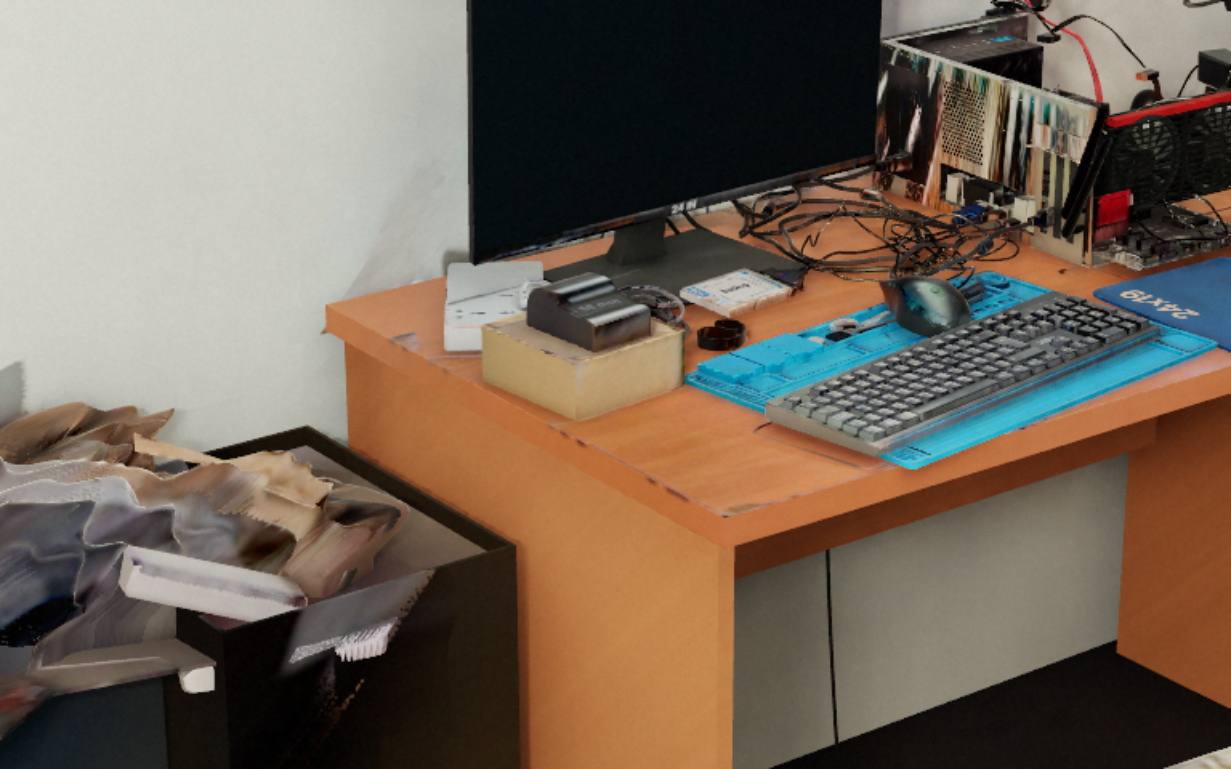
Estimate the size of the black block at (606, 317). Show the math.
True size ≈ 11.9 cm
Opposite edges: (533, 288), (649, 334)
Size in pixels = √((649 − 533)² + (334 − 288)²) = 125 px
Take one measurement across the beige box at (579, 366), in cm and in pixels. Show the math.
True size ≈ 19.4 cm
Opposite edges: (482, 362), (684, 372)
Size in pixels = √((684 − 482)² + (372 − 362)²) = 202 px
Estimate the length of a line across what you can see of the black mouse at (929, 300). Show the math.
True size ≈ 7.0 cm
Opposite edges: (893, 313), (959, 291)
Size in pixels = √((959 − 893)² + (313 − 291)²) = 70 px
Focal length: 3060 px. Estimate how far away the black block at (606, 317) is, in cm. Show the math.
Depth = focal length × true size / size in pixels = 3060 × 11.9 / 125 = 291.3 cm
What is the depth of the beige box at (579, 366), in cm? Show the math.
Depth = focal length × true size / size in pixels = 3060 × 19.4 / 202 = 293.9 cm
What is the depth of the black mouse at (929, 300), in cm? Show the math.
Depth = focal length × true size / size in pixels = 3060 × 7.0 / 70 = 306.0 cm
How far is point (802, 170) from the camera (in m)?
3.283
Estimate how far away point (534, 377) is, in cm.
288.3
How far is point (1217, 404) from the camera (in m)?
3.814
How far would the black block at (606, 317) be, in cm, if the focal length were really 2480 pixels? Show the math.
Depth = focal length × true size / size in pixels = 2480 × 11.9 / 125 = 236.1 cm
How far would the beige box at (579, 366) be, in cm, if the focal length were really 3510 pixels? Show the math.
Depth = focal length × true size / size in pixels = 3510 × 19.4 / 202 = 337.1 cm
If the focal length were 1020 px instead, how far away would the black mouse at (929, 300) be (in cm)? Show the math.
Depth = focal length × true size / size in pixels = 1020 × 7.0 / 70 = 102.0 cm
